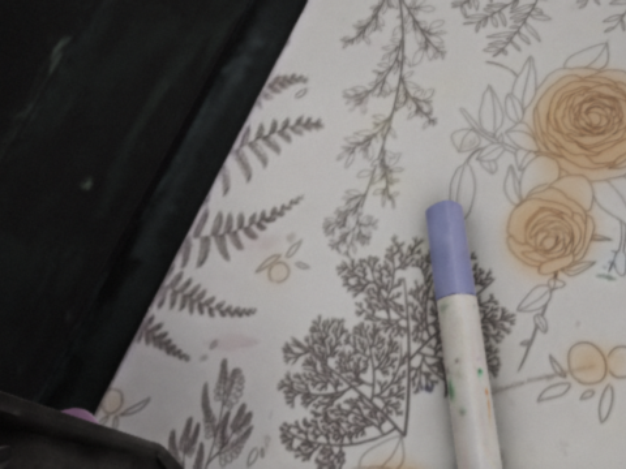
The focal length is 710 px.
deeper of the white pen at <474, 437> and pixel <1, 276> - Pixel <1, 276>
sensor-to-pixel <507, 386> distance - 219 mm
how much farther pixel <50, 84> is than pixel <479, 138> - 45 mm
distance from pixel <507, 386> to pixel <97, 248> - 153 mm
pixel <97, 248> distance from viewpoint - 263 mm
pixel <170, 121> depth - 272 mm
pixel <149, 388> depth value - 241 mm
